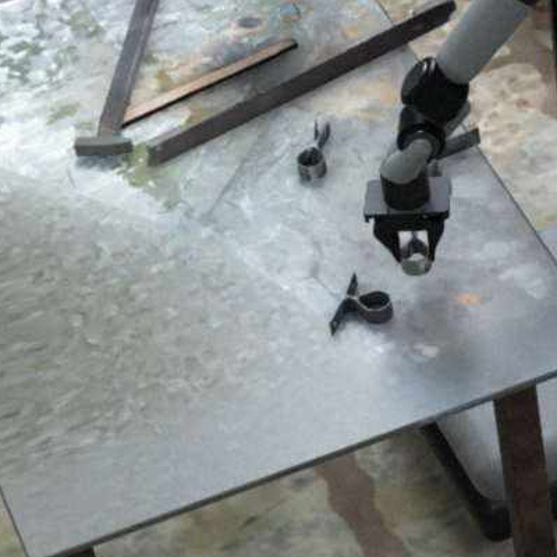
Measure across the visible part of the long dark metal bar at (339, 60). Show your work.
True span ≈ 48.2 cm
Edges: (149, 155), (455, 3)
Apparent span = sqrt((455 - 149)^2 + (155 - 3)^2) = 342 px
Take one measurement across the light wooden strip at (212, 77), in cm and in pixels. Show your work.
True span ≈ 26.4 cm
Edges: (123, 118), (296, 40)
Apparent span = sqrt((296 - 123)^2 + (118 - 40)^2) = 190 px
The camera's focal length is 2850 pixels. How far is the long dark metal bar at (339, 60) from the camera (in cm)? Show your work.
Distance = focal length * true span / apparent span = 2850 * 48.2 / 342 = 401.7 cm
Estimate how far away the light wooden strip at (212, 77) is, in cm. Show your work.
Distance = focal length * true span / apparent span = 2850 * 26.4 / 190 = 396.0 cm
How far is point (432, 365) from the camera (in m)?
3.430
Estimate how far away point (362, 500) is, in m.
4.366
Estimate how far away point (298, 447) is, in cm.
336.6
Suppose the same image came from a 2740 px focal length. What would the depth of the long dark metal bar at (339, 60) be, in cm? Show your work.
Distance = focal length * true span / apparent span = 2740 * 48.2 / 342 = 386.2 cm
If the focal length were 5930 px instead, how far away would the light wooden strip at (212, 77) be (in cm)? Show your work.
Distance = focal length * true span / apparent span = 5930 * 26.4 / 190 = 824.0 cm
